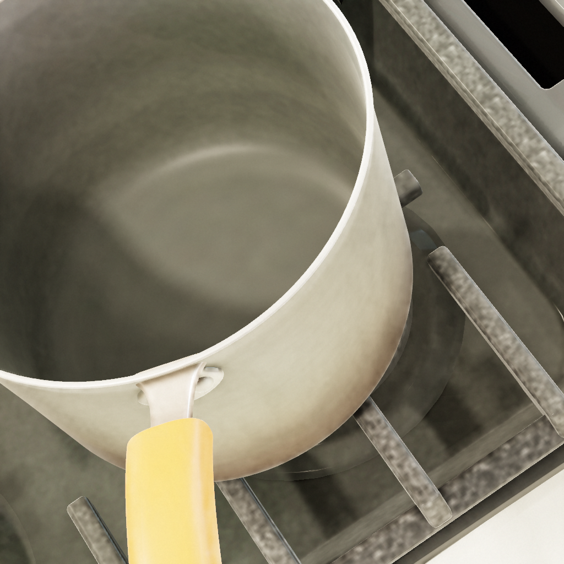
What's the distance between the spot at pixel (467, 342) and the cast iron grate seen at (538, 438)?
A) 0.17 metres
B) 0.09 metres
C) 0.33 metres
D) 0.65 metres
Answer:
B) 0.09 metres
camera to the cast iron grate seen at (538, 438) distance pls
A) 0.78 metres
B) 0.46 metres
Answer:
A) 0.78 metres
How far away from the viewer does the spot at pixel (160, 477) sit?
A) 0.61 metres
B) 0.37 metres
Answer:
A) 0.61 metres
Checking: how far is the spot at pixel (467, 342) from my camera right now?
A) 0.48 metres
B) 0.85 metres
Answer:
B) 0.85 metres
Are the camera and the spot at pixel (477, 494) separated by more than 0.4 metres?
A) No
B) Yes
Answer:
B) Yes
